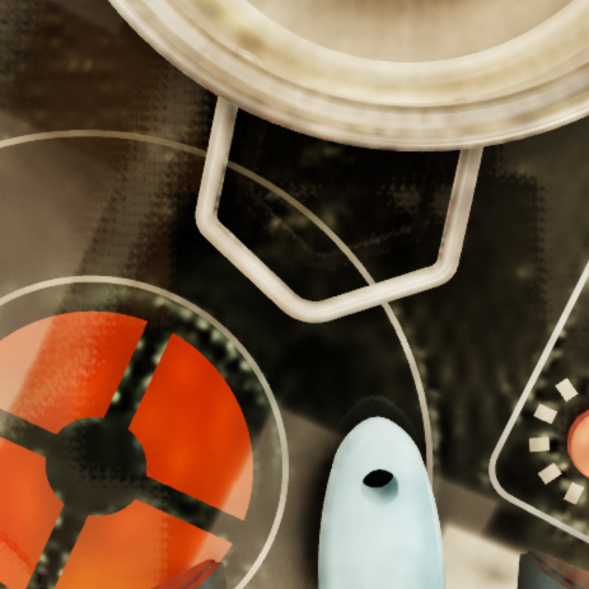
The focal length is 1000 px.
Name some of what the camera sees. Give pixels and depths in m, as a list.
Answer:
- spoon (360, 531): 0.152 m

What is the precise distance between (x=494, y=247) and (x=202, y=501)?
0.202ft

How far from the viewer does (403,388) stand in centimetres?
15.9

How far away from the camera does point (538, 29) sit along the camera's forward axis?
0.482 feet

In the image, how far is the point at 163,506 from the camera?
0.541 feet

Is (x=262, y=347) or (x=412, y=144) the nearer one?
(x=412, y=144)

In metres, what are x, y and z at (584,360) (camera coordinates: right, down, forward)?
(0.045, 0.010, 0.157)

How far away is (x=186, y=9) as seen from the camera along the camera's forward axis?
0.133 m

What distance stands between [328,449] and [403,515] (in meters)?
0.017

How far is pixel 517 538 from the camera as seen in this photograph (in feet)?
0.533

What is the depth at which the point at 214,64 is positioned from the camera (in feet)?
0.412

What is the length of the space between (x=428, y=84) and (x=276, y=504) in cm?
7.1

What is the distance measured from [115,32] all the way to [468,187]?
0.201 ft

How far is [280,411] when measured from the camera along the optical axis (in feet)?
0.528

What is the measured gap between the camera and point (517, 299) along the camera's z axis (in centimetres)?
15.6

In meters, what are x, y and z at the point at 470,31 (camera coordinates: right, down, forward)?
(0.026, -0.039, 0.148)

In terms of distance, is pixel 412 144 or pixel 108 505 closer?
pixel 412 144

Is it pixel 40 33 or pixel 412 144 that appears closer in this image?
pixel 412 144
